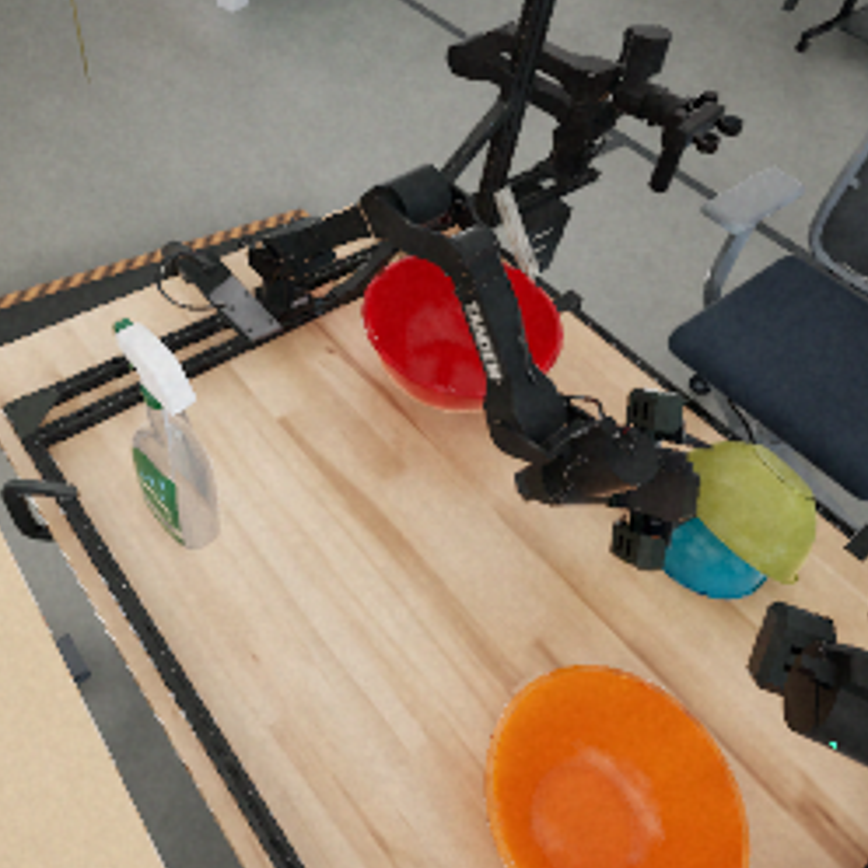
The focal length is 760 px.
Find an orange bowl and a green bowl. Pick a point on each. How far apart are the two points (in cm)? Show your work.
Orange bowl: at (603, 831), depth ≈ 70.1 cm
Green bowl: at (736, 484), depth ≈ 81.4 cm
Difference across the image ≈ 34.8 cm
Depth difference = 81.4 − 70.1 = 11.3 cm
Distance = √(difference across the image² + depth difference²) = √(34.8² + 11.3²) = 36.6 cm
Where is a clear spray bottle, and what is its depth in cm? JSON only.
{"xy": [183, 484], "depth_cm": 73.9}
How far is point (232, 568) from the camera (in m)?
0.836
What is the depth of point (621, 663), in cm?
81.0
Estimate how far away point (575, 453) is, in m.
0.718
